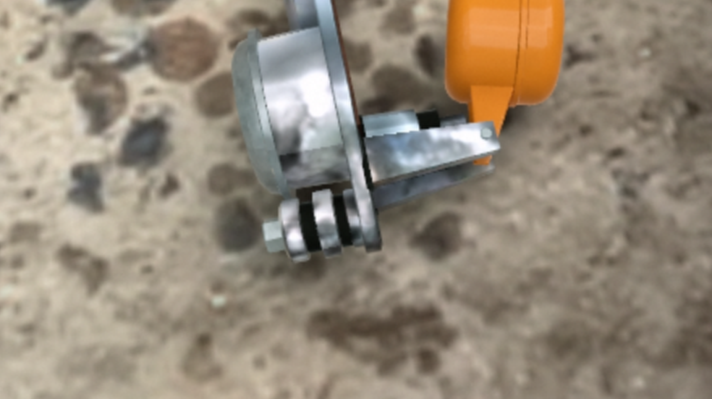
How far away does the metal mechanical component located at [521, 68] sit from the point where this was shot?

The metal mechanical component located at [521, 68] sits about 14.1cm away.

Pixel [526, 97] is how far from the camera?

Looks like 14.8cm.

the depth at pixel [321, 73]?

Somewhere near 13.7cm.

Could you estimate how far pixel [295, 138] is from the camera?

Maybe 13.8cm.

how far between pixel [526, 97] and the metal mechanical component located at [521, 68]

Straight line: 0.8cm.

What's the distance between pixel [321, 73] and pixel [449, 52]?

2.5cm or so.

